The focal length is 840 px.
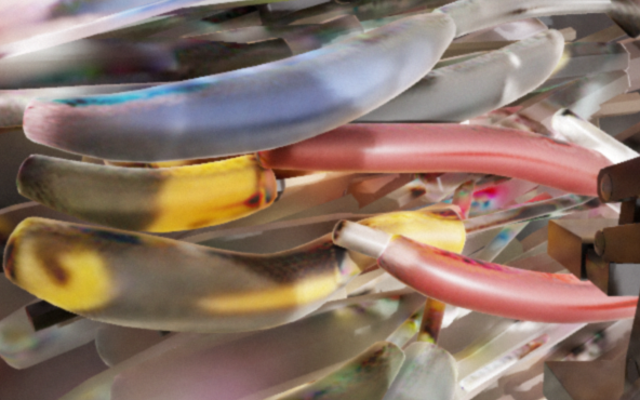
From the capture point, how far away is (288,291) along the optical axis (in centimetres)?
19.4

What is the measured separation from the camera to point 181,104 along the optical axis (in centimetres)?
15.3

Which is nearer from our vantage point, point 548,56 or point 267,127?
point 267,127

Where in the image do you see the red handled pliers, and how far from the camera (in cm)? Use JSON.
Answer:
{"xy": [556, 160], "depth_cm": 22.7}

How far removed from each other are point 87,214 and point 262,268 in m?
0.042

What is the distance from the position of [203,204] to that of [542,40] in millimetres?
132

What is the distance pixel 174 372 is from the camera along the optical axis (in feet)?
0.645

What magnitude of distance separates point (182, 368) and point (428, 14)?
110 mm

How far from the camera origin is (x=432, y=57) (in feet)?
0.689

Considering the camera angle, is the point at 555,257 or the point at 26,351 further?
the point at 26,351

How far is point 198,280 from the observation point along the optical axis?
0.183m

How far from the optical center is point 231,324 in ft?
0.623

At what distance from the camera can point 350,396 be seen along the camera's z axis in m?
0.188

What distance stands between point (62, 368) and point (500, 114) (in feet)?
0.516

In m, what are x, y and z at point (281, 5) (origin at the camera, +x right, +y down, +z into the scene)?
(-0.012, -0.060, 0.258)

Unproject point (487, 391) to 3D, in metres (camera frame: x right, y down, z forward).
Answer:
(0.050, 0.058, 0.256)

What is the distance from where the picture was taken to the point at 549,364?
0.574ft

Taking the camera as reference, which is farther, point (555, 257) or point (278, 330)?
point (278, 330)
